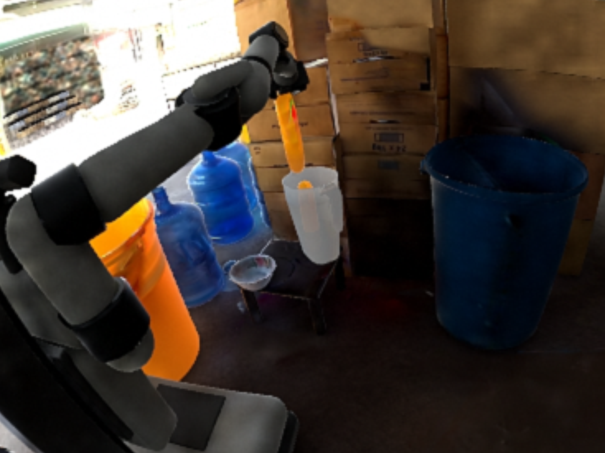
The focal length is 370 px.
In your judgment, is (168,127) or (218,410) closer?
(168,127)

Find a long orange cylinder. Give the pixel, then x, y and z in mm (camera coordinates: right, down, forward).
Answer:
[297,165], at (-15, -173, 1044)

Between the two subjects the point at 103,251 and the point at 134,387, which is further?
the point at 103,251

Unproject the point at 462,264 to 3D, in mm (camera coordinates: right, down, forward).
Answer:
(401, 96, 870)

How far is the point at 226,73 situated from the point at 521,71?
90.8 centimetres

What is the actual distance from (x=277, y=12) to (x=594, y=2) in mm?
1014

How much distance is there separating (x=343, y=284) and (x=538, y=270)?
2.332ft

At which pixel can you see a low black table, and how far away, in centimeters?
(289, 254), 127.9 centimeters

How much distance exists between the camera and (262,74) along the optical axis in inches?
20.08

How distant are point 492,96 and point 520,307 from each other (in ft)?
2.096

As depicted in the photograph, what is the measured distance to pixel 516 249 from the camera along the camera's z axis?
751mm

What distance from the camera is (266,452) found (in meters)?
0.668

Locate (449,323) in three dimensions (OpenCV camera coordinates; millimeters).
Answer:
(437, 295, 1027)

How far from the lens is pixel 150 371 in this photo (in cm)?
99.4

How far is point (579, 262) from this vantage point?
1.104 meters

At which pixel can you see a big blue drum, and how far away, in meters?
[492, 210], 0.734 meters

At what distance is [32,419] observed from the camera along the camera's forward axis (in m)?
0.360

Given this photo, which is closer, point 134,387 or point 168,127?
point 168,127

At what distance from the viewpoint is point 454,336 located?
1.028 m

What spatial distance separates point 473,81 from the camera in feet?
3.238
